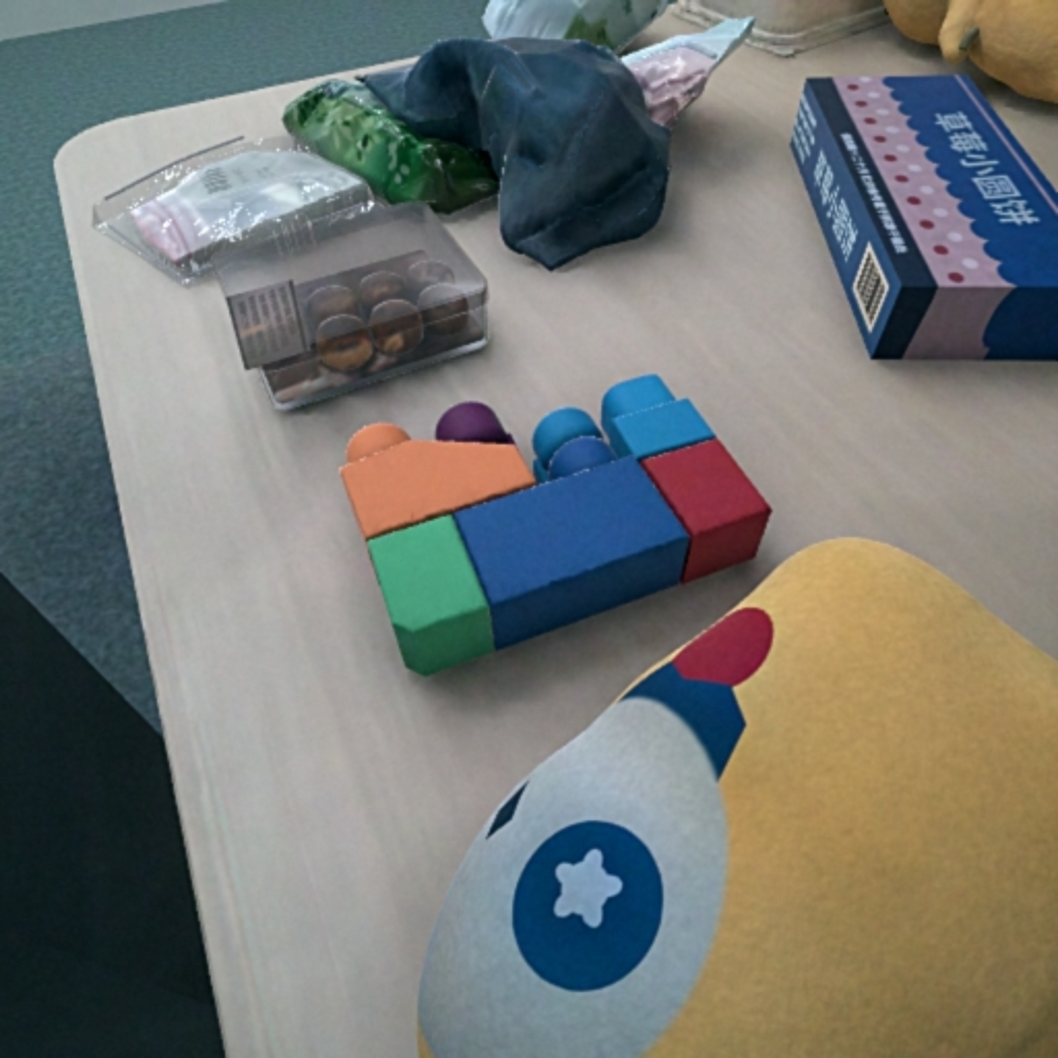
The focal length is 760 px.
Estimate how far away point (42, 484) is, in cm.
132.3
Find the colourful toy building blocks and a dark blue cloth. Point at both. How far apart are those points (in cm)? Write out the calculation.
Colourful toy building blocks: at (472, 594), depth ≈ 24.0 cm
Dark blue cloth: at (465, 94), depth ≈ 41.9 cm
Offset across the image ≈ 26.1 cm
Depth offset = 41.9 − 24.0 = 17.9 cm
Distance = √(offset across the image² + depth offset²) = √(26.1² + 17.9²) = 31.6 cm
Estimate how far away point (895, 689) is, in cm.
14.9
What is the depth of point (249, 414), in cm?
33.9
